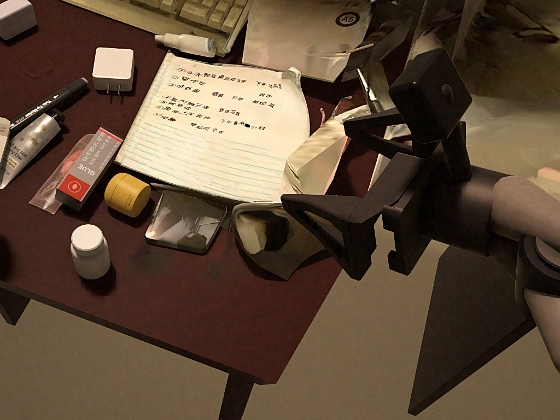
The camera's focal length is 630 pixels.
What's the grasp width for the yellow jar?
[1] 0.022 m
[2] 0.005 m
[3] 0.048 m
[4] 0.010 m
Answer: [3]
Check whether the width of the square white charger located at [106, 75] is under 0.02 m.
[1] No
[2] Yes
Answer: [1]
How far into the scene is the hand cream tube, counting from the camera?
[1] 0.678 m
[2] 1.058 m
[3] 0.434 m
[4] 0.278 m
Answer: [1]
